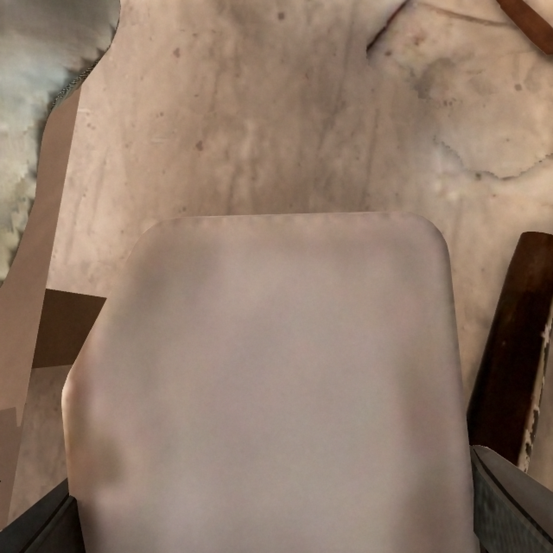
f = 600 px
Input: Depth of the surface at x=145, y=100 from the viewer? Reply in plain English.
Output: 38.7 cm, roughly.
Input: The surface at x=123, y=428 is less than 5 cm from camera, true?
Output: No.
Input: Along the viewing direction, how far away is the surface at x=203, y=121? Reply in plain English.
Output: The camera is 38.5 cm from the surface at x=203, y=121.
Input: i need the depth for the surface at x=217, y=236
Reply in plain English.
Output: Roughly 8.2 cm.
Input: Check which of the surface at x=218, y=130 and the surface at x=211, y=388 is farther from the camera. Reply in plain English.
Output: The surface at x=218, y=130 is the more distant one.
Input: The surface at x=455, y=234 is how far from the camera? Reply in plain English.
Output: The surface at x=455, y=234 sits about 38.0 cm away.
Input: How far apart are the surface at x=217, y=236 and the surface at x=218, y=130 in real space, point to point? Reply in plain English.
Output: It's about 31.7 cm.
